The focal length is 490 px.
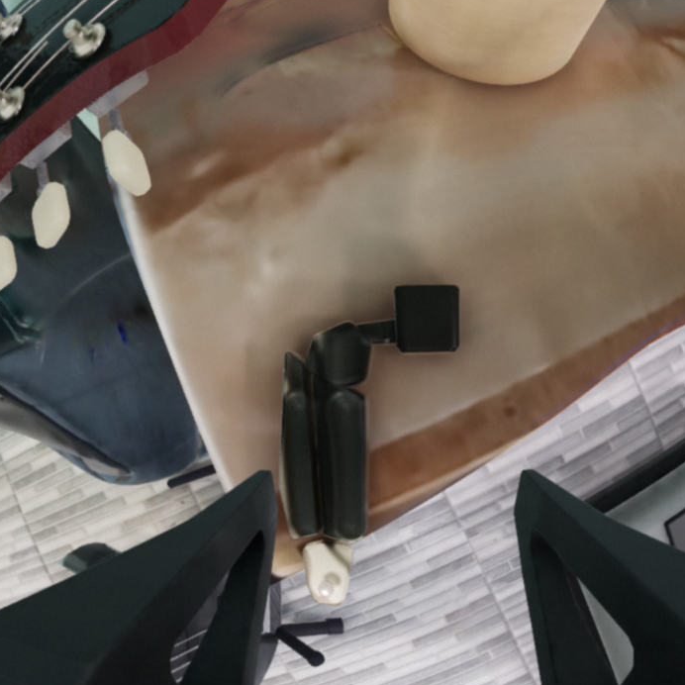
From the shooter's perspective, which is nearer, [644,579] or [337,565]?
[644,579]

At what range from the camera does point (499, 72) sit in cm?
17.5

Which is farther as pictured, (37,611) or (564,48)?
(564,48)

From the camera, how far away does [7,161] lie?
0.129 metres

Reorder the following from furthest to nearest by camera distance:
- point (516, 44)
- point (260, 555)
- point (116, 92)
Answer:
point (516, 44) → point (116, 92) → point (260, 555)

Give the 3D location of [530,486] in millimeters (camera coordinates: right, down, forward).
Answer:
(41, 32, 100)

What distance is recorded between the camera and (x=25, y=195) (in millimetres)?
337

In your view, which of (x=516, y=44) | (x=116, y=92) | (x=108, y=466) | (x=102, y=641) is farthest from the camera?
(x=108, y=466)

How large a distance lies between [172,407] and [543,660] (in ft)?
2.391

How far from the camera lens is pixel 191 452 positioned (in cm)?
76.8

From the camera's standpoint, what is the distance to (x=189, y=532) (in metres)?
0.075

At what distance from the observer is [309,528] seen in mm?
158

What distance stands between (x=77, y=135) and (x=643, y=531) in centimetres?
85.6

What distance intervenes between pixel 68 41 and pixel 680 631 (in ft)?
0.609

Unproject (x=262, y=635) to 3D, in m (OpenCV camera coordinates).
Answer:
(-0.125, 0.425, 0.629)

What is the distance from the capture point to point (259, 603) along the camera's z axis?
96 millimetres

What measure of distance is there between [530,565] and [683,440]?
0.800 meters

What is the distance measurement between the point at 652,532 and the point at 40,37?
777mm

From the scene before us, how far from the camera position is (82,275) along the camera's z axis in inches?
17.48

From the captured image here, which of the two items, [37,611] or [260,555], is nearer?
[37,611]

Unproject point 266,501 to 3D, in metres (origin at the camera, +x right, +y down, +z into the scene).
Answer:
(-0.018, 0.036, 0.107)

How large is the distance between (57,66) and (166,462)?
0.677 m

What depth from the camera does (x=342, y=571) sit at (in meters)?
0.159
